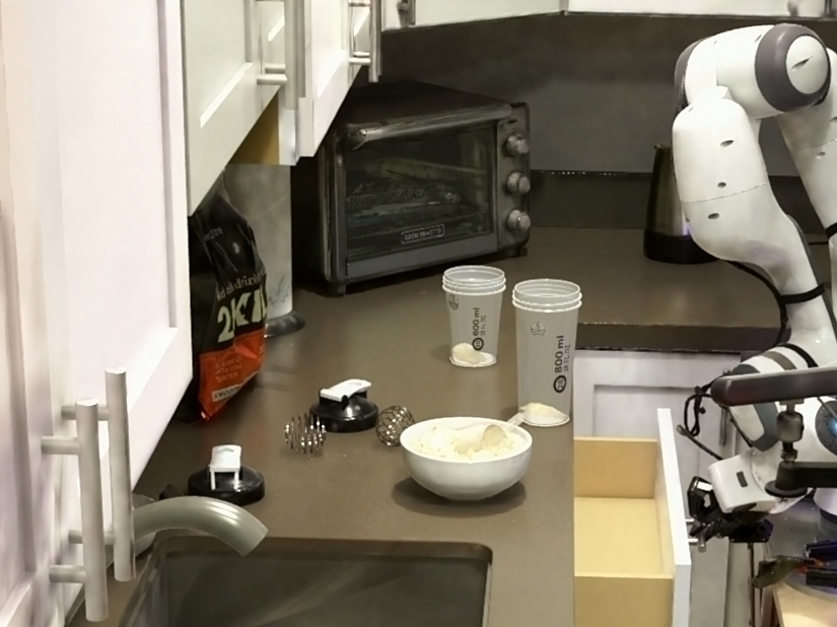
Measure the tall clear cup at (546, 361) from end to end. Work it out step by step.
True span: about 20.1 cm
Endpoints: (546, 279), (546, 425)
Apparent span = 425 - 279 = 146 px
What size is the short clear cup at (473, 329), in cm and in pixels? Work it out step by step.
True span: about 15.5 cm
Endpoints: (473, 265), (473, 367)
Apparent span = 367 - 265 = 102 px
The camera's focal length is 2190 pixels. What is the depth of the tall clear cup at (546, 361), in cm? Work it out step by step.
Depth = focal length * true span / apparent span = 2190 * 20.1 / 146 = 301.5 cm
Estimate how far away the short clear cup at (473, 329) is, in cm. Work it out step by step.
Depth = focal length * true span / apparent span = 2190 * 15.5 / 102 = 332.8 cm
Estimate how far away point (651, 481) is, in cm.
321.5
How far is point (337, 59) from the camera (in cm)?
278.8
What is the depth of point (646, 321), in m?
3.49
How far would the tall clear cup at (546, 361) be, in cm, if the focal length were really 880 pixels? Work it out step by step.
Depth = focal length * true span / apparent span = 880 * 20.1 / 146 = 121.2 cm
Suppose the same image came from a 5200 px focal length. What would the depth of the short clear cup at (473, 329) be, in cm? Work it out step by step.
Depth = focal length * true span / apparent span = 5200 * 15.5 / 102 = 790.2 cm
